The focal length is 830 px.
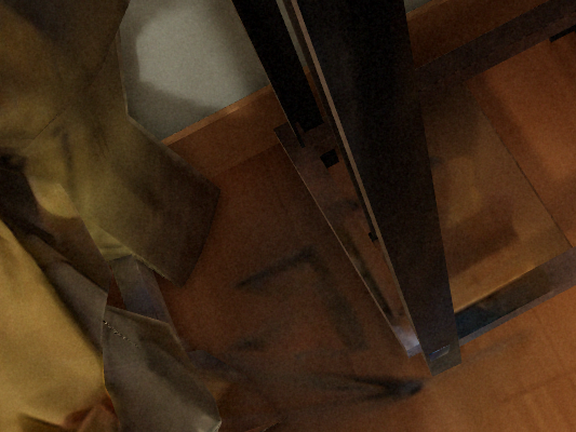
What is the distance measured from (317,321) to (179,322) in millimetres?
158

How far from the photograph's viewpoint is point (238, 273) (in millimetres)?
944

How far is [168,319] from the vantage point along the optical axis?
0.859 m

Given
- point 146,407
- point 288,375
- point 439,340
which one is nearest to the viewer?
point 146,407

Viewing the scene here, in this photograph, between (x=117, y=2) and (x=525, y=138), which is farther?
(x=525, y=138)

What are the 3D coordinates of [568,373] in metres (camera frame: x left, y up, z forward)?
(-0.280, -0.157, 0.824)

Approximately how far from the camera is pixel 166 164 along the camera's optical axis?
34.22 inches

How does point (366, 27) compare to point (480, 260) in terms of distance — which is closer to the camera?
point (366, 27)

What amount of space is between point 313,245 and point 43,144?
0.375 metres

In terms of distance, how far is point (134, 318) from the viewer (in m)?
0.661

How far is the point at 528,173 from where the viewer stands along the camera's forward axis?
2.987 ft

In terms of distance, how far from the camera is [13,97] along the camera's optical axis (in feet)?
1.845

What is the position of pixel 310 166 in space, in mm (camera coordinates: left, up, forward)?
(-23, 49, 834)

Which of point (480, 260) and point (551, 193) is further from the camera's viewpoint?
point (551, 193)

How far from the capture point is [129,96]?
82.2 cm

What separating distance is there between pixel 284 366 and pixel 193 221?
19.1cm

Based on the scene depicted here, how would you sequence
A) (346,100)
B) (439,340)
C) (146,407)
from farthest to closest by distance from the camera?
1. (439,340)
2. (146,407)
3. (346,100)

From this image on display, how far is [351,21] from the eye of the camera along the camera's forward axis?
0.295 m

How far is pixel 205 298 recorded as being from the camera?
94.2cm

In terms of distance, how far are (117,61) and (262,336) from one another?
34.8cm

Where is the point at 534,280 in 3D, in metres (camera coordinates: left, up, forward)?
(-0.229, -0.060, 0.768)

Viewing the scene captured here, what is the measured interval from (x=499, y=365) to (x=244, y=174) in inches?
14.41

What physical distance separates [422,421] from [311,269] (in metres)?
0.204
